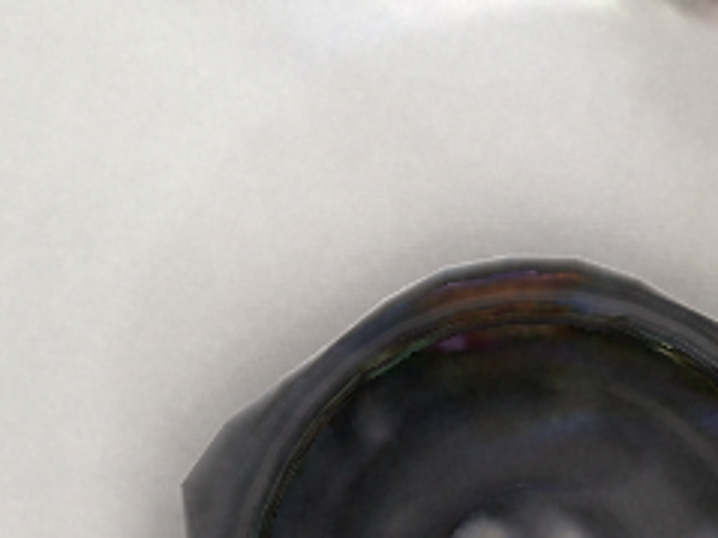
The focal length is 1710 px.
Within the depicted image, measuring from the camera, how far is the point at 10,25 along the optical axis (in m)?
0.149

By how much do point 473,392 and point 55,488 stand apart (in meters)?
0.035

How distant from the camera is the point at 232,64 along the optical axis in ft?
0.483

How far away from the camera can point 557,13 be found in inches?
5.74

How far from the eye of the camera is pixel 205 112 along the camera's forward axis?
0.481 feet

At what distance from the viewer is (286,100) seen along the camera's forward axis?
0.480ft

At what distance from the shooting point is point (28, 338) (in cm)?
14.5

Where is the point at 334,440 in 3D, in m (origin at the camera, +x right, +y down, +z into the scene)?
(-0.002, 0.013, 0.135)

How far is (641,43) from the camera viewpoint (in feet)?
0.475

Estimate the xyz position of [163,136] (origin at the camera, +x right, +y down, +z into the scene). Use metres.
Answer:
(-0.017, -0.011, 0.147)

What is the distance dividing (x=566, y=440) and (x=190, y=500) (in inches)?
1.18

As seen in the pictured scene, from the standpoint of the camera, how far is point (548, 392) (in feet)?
0.450

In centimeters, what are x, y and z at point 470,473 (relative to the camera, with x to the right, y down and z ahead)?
(0.9, 1.6, 13.7)

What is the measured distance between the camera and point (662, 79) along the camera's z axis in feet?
0.473

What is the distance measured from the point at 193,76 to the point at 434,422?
0.120ft

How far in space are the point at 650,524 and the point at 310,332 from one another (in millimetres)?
32

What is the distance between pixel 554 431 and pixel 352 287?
0.068 ft

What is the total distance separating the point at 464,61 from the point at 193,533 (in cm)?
4.6
